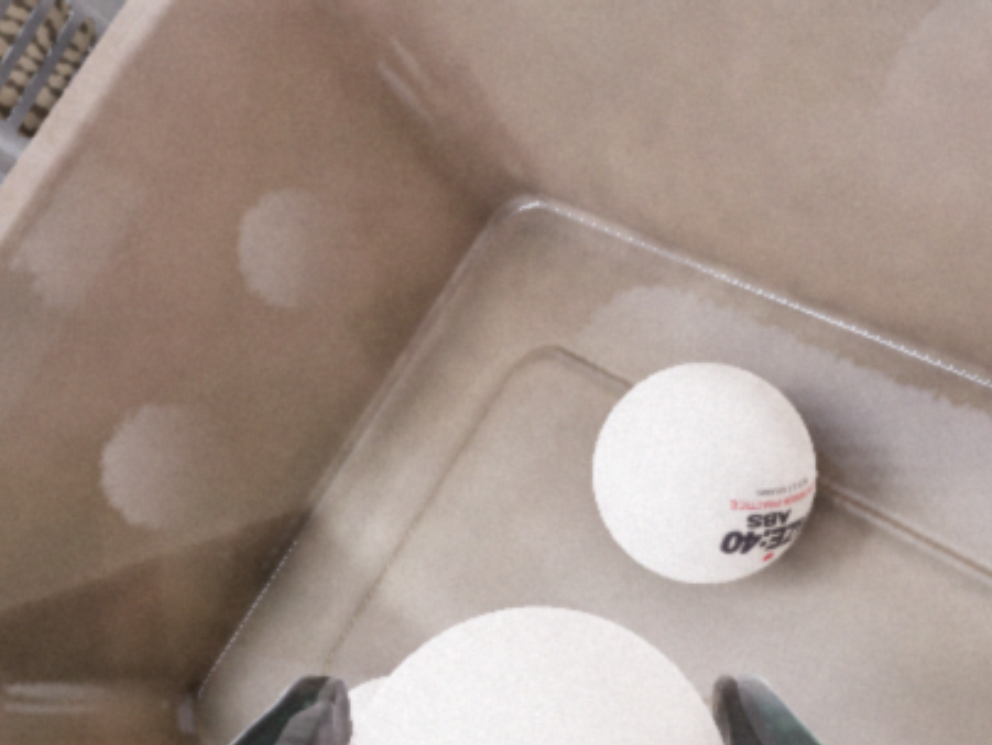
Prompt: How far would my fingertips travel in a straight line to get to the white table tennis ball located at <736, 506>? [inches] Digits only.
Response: 2.2

